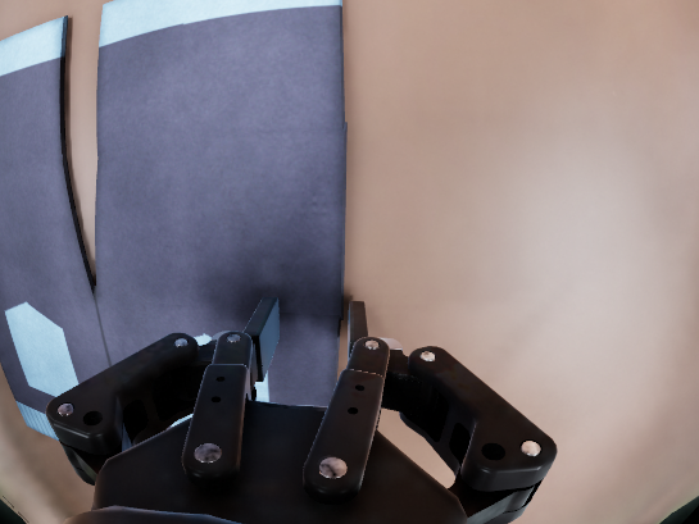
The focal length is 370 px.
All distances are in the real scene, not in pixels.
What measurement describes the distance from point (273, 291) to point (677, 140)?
0.233 meters

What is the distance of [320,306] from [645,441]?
295mm

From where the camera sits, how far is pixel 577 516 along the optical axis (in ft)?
0.792

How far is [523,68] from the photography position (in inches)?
5.25

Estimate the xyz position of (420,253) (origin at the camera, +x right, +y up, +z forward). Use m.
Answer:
(0.032, 0.004, 0.162)

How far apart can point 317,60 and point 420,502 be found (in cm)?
14.9

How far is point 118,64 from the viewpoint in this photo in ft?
0.424

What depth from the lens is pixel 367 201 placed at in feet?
0.509

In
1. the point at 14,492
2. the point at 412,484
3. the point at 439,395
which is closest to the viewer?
the point at 412,484

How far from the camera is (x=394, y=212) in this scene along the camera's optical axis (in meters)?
0.156

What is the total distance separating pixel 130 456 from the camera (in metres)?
0.065

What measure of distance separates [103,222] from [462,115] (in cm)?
17.7

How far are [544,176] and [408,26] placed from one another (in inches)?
3.52

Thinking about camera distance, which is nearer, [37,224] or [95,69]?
[95,69]

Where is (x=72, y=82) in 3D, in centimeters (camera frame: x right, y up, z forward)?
(-14.3, 9.4, 13.5)

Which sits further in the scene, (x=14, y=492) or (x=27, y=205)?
(x=14, y=492)

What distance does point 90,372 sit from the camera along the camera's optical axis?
186mm

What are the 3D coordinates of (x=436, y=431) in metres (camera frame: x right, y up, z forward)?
(0.029, -0.056, 0.109)

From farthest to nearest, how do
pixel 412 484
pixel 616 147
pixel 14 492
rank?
1. pixel 14 492
2. pixel 616 147
3. pixel 412 484

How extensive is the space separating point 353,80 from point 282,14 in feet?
0.135

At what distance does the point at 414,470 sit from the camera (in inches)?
2.81

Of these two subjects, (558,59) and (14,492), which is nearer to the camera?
(558,59)

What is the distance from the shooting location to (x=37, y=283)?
0.548 ft
